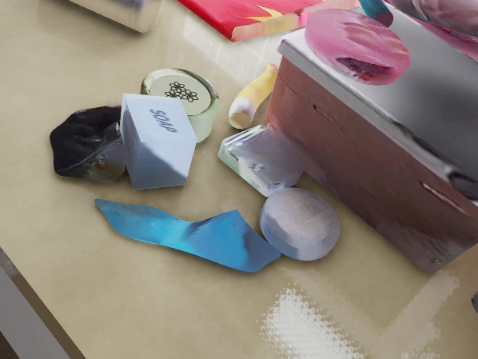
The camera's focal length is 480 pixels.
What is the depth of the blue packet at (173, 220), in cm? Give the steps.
Actual span ≈ 17.7 cm
Edges: (96, 198), (280, 252)
Span in the image = √((280 − 96)² + (252 − 198)²) = 192 px
Distance from the camera = focal length × actual span ÷ span in the image = 480 × 17.7 ÷ 192 = 44.2 cm
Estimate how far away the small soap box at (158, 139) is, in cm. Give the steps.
Actual span ≈ 8.8 cm
Edges: (154, 95), (163, 187)
Span in the image = √((163 − 154)² + (187 − 95)²) = 92 px
Distance from the camera = focal length × actual span ÷ span in the image = 480 × 8.8 ÷ 92 = 45.9 cm
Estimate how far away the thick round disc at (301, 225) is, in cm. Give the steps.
Actual span ≈ 7.8 cm
Edges: (263, 206), (335, 242)
Span in the image = √((335 − 263)² + (242 − 206)²) = 80 px
Distance from the camera = focal length × actual span ÷ span in the image = 480 × 7.8 ÷ 80 = 46.8 cm
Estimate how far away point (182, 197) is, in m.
0.470
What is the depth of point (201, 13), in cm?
69.1
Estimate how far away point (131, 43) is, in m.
0.612
